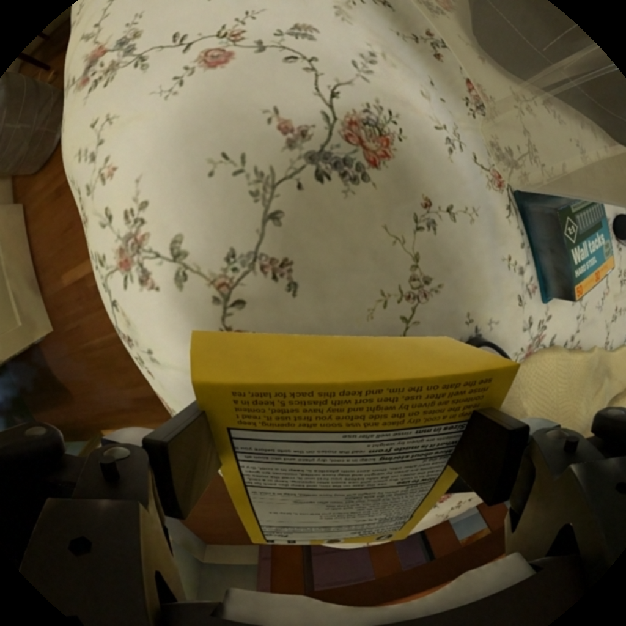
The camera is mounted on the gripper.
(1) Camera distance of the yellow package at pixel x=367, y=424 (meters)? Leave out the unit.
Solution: 0.062
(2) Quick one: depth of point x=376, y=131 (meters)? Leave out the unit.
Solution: 0.133
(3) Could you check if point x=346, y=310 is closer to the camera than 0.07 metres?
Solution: No.
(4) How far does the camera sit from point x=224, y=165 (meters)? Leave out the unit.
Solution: 0.130
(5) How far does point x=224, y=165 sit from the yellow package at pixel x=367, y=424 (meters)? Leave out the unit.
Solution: 0.144
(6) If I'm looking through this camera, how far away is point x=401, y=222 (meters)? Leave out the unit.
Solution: 0.151
